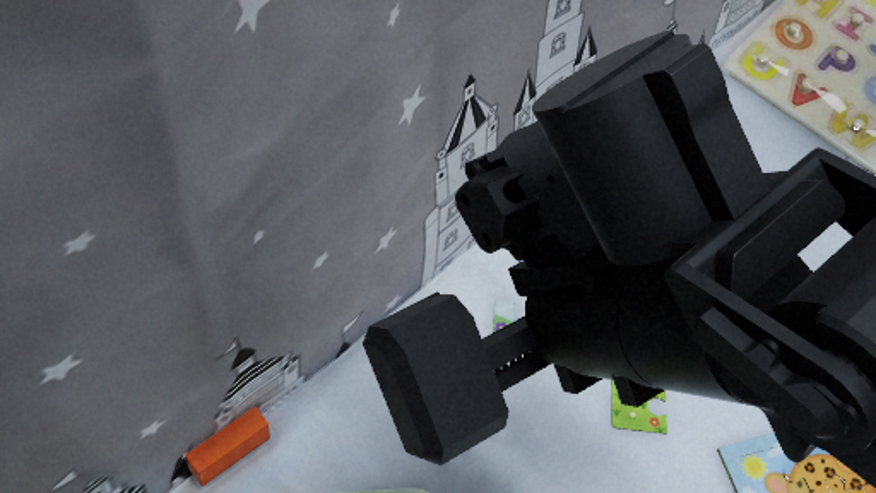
> Along its longest axis, how long is the small orange block?
5.9 centimetres
